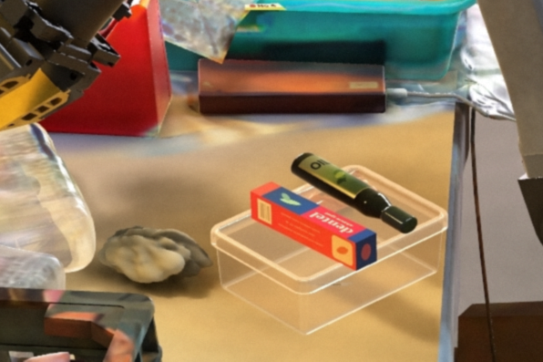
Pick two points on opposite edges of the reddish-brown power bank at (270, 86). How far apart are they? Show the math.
True size: about 14.2 cm
Edge pixels: (198, 86), (385, 86)
Size in pixels = 385 - 198 = 187 px
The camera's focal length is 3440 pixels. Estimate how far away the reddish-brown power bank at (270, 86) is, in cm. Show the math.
Distance from the camera = focal length * true size / size in pixels = 3440 * 14.2 / 187 = 261.2 cm
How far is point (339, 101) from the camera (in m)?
2.62
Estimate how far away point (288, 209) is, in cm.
236.3
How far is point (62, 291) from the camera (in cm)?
200.8
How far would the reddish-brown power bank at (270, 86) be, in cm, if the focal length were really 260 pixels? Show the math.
Distance from the camera = focal length * true size / size in pixels = 260 * 14.2 / 187 = 19.7 cm
